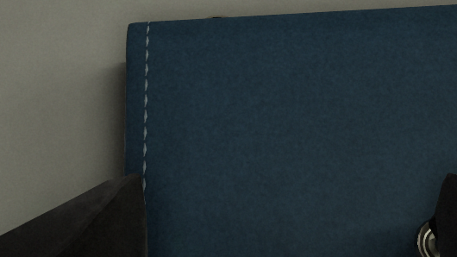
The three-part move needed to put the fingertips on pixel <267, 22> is 0.001 m left, 0.016 m up and 0.041 m forward.
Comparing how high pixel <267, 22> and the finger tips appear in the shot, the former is higher.
